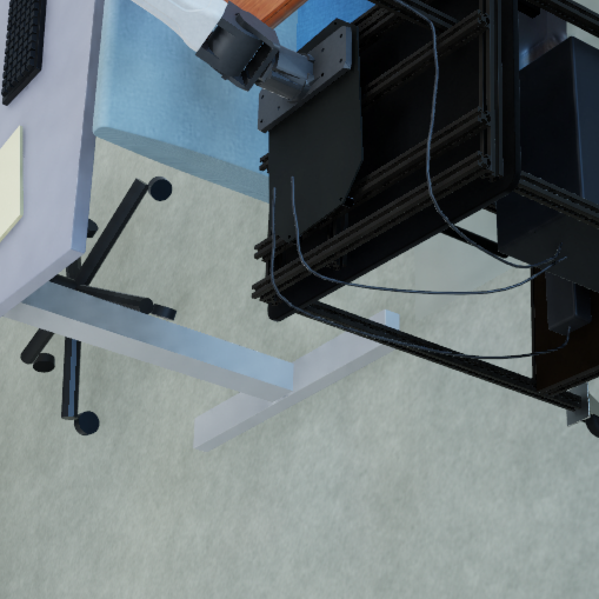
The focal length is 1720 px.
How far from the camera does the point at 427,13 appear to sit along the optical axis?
83.73 inches

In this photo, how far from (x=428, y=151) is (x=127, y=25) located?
78.8 centimetres

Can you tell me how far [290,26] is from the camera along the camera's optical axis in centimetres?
283.1

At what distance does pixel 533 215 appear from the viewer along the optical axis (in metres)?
2.202

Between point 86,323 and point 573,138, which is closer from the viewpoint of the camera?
point 573,138

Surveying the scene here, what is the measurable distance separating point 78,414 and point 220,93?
1.585m

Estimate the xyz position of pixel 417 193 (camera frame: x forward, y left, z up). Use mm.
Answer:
(2075, -142, 128)

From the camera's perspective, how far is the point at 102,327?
3159mm

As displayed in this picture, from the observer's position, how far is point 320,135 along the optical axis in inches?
88.98

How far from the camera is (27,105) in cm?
309.3

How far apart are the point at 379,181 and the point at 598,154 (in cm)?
28.7

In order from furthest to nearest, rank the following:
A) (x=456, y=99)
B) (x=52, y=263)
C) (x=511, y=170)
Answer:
(x=52, y=263) > (x=456, y=99) > (x=511, y=170)

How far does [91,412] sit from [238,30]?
2.007 metres

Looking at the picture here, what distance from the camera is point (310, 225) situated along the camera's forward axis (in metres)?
2.215

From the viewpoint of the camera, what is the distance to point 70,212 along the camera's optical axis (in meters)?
2.794

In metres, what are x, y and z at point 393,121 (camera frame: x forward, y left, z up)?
(2.234, -0.123, 0.231)

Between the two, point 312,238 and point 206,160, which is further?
point 206,160
